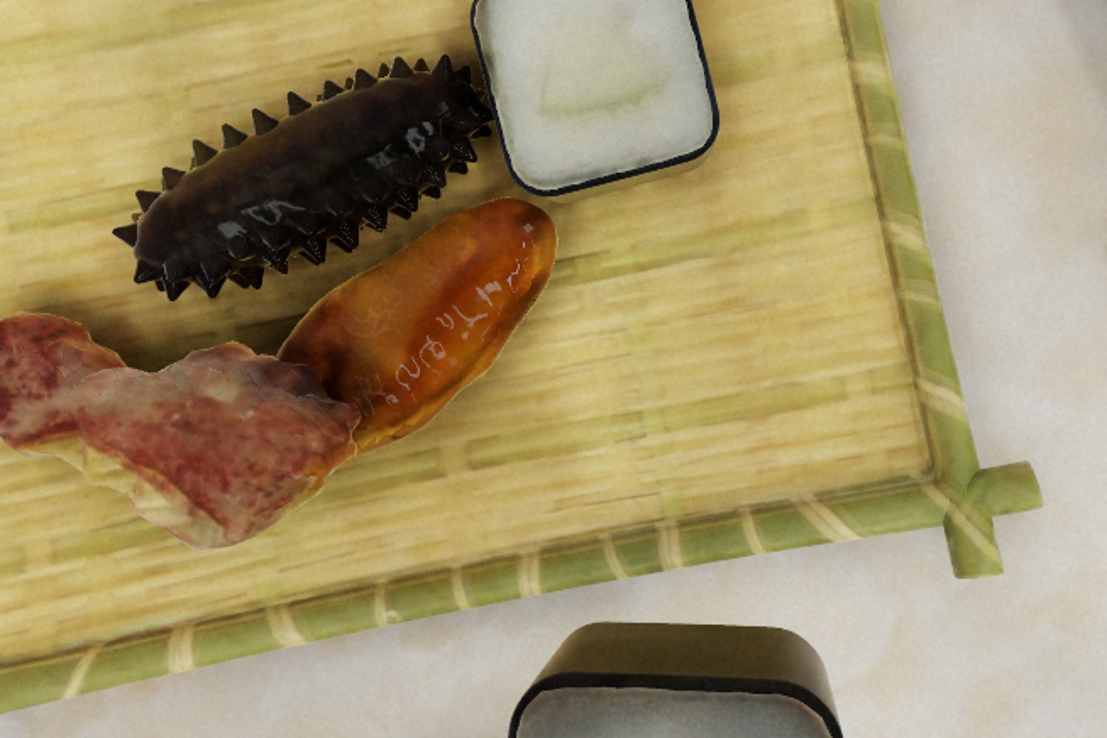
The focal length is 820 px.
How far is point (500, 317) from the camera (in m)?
0.16
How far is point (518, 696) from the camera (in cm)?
18.3
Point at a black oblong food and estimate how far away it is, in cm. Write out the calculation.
Position in the image: (246, 183)
Edges: (277, 120), (338, 247)
Span in pixels = sqrt((338 - 277)^2 + (247 - 120)^2) = 141 px
Actual span ≈ 2.6 cm
Distance from the camera = focal length * actual span / span in pixels = 820 * 2.6 / 141 = 15.1 cm
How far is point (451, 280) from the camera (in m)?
0.15
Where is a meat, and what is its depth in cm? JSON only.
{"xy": [266, 417], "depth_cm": 13.7}
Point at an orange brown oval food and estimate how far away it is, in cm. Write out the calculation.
Position in the image: (380, 366)
Edges: (390, 257), (480, 375)
Span in pixels = sqrt((480 - 390)^2 + (375 - 257)^2) = 148 px
Actual span ≈ 2.9 cm
Distance from the camera = focal length * actual span / span in pixels = 820 * 2.9 / 148 = 16.1 cm
